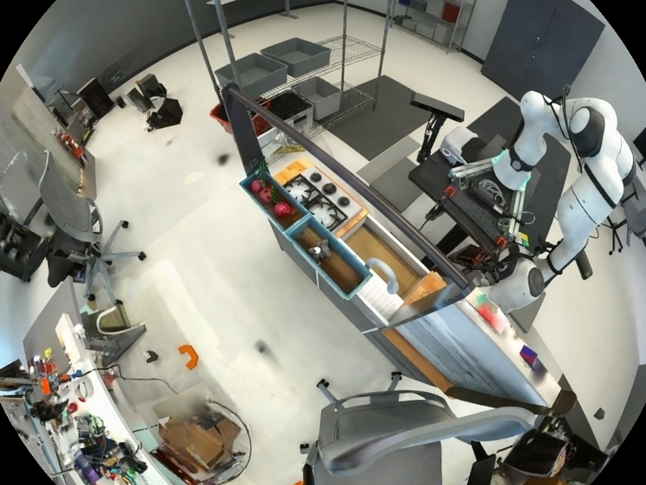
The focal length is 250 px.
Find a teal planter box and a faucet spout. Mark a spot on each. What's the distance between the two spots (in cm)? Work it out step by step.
Teal planter box: pixel (303, 235), depth ≈ 76.4 cm
Faucet spout: pixel (381, 265), depth ≈ 63.0 cm
Gap across the image ≈ 22.8 cm
Depth gap = 76.4 − 63.0 = 13.4 cm
Straight-line distance = √(gap across the image² + depth gap²) = √(22.8² + 13.4²) = 26.4 cm
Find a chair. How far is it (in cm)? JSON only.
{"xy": [397, 442], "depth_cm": 28.5}
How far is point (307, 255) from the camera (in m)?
0.696
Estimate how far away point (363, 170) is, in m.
1.738
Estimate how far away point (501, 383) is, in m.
0.379
